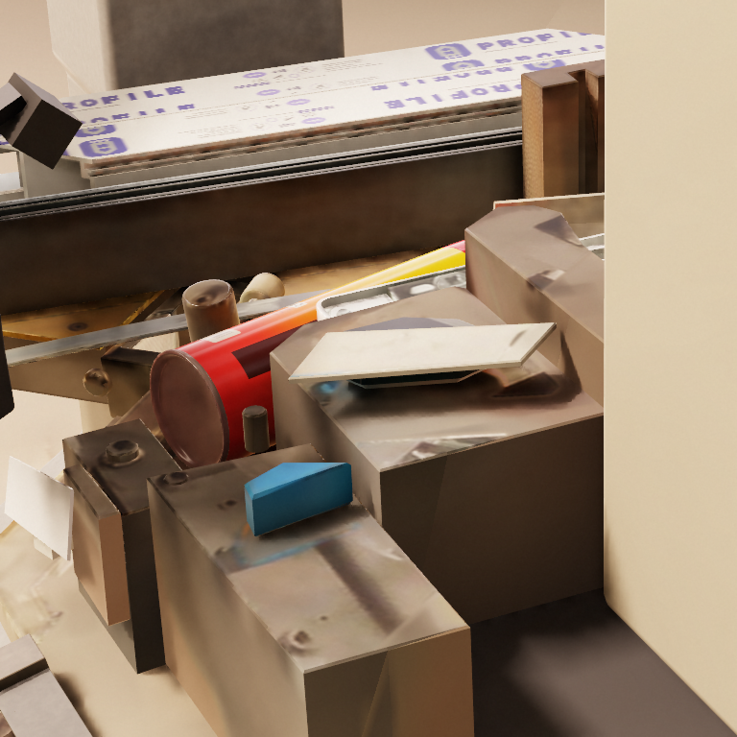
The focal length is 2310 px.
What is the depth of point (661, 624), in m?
0.999
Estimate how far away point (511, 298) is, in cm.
110.3
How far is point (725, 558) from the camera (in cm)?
93.1
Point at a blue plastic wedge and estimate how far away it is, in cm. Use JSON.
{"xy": [299, 495], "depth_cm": 99.9}
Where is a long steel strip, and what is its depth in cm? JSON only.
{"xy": [154, 331], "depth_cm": 127.2}
